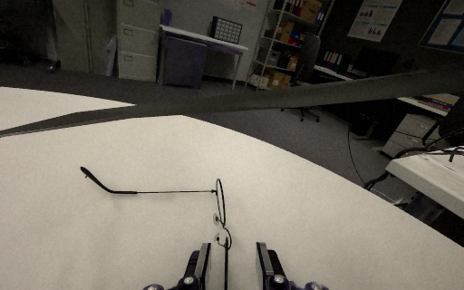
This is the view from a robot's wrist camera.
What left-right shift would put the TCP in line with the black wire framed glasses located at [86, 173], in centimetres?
13.4 centimetres left
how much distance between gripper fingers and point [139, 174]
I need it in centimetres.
14.9 centimetres
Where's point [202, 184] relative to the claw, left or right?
left
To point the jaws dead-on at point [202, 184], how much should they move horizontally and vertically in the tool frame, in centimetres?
3.8 centimetres left, 2.6 centimetres up
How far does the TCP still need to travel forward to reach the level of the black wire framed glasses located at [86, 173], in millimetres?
33 millimetres
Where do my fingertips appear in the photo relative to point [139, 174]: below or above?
below
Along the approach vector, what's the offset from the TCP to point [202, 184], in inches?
4.0 inches
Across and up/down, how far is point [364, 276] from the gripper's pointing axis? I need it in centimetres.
13.0 centimetres right, 5.0 centimetres down
